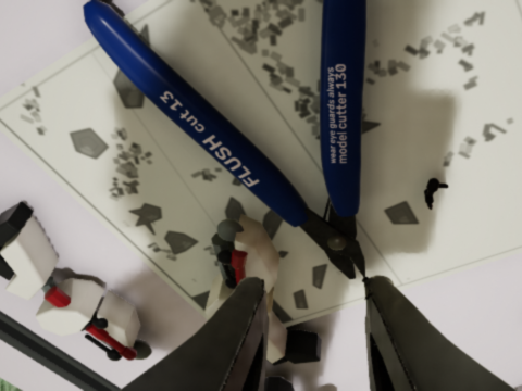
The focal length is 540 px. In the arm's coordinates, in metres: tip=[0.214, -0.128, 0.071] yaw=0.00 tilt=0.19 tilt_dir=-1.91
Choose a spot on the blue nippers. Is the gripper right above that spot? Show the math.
Blue nippers: pixel (338, 15)
Spot straight below the gripper: (328, 148)
Gap right in the image: about 0.002 m
Gap up in the image: about 0.044 m
Image right, in the arm's axes = (cos(yaw), sin(yaw)) = (cos(0.00), sin(0.00)) = (1.000, 0.000)
Image up, in the arm's axes = (-sin(yaw), cos(yaw)) = (0.000, 1.000)
Move = gap right * image right + gap up * image up = 0.002 * (1.000, 0.000) + 0.044 * (0.000, 1.000) = (0.002, 0.044) m
Target = tip + move = (0.214, -0.128) + (0.002, 0.044) = (0.216, -0.084) m
Distance to move = sqrt(0.002^2 + 0.044^2) = 0.044 m
Lined up (within 0.02 m)? 0.044 >= 0.02, so no
